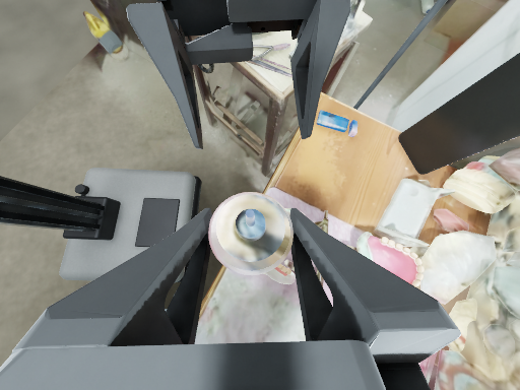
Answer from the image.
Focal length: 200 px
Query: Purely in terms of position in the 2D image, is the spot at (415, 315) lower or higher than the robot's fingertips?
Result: Lower.
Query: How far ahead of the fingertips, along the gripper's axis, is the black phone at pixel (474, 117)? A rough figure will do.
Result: 15 centimeters.
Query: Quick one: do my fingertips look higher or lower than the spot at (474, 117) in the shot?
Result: Lower.
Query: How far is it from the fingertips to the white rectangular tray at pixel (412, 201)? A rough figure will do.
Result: 29 centimeters.
